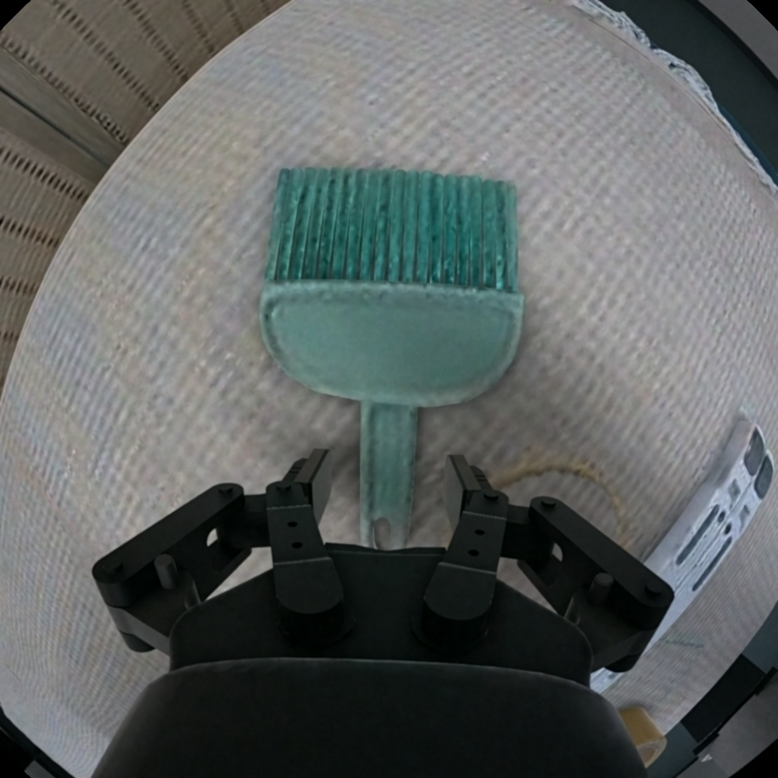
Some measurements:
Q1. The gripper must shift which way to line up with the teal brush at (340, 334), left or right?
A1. left

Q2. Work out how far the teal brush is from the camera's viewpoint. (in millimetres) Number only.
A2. 158

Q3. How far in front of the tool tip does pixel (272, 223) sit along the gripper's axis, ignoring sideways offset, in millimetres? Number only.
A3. 26

